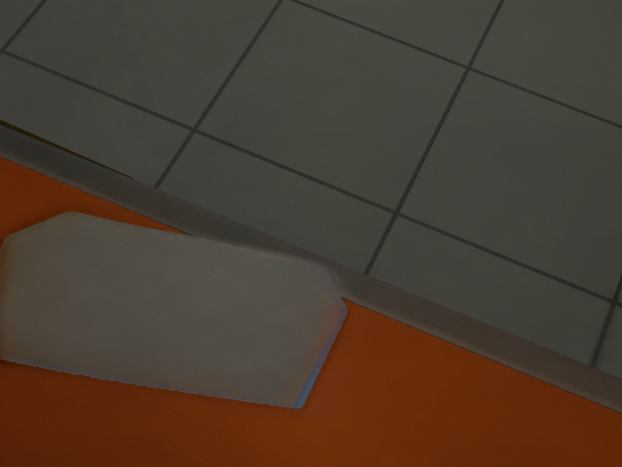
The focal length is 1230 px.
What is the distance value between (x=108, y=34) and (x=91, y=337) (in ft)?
4.33

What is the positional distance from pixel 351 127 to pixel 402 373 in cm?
122.1

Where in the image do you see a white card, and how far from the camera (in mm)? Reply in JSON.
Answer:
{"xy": [243, 348], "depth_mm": 498}

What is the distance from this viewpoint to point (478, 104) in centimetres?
175.7

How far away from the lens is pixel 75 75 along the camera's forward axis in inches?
67.14

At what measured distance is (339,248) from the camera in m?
1.58

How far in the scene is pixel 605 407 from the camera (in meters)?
0.50

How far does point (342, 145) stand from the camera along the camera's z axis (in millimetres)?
1685

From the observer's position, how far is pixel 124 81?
1.71 metres

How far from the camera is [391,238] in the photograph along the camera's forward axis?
1.60m

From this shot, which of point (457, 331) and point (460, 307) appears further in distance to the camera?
point (460, 307)

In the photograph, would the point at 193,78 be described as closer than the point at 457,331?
No

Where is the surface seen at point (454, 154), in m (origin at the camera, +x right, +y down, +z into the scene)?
(0.197, -0.109, 1.697)

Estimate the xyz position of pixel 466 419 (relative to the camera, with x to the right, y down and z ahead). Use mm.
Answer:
(62, 74, 491)

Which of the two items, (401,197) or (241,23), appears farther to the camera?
(241,23)

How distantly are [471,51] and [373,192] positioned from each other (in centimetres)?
31.6

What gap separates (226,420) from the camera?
47.9 centimetres

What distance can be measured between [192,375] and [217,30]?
1.35 metres
